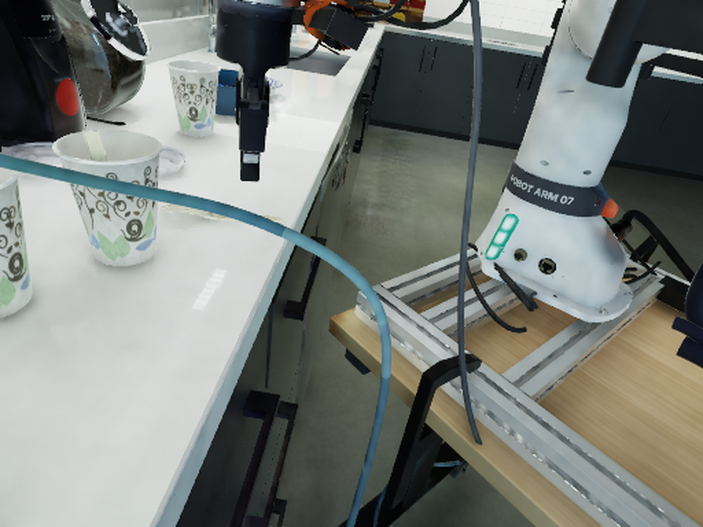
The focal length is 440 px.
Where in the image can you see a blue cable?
(383, 328)

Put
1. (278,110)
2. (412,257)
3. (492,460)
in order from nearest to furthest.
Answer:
(492,460), (278,110), (412,257)

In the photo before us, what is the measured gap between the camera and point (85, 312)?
383 mm

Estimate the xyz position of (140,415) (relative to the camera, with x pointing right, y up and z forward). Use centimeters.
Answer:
(-14.6, -10.5, 30.6)

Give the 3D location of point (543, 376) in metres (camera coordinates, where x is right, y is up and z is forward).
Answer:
(0.212, -0.125, 0.490)

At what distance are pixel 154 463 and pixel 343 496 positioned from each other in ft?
3.419

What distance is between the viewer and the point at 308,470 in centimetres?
123.6

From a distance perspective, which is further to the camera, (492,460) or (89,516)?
(492,460)

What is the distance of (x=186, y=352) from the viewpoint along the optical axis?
36.1 centimetres

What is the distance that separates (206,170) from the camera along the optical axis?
0.676 meters

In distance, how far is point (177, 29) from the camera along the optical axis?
4.542 ft

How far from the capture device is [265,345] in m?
0.525

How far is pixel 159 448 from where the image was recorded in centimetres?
28.8

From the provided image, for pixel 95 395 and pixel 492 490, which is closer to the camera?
pixel 95 395

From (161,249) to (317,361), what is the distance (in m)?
1.173

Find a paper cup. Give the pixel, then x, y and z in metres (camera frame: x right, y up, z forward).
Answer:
[187, 87], at (-0.276, 0.296, 0.743)

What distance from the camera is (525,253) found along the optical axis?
59.6cm

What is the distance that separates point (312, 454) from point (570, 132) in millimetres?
1097

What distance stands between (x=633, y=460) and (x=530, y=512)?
0.138 metres
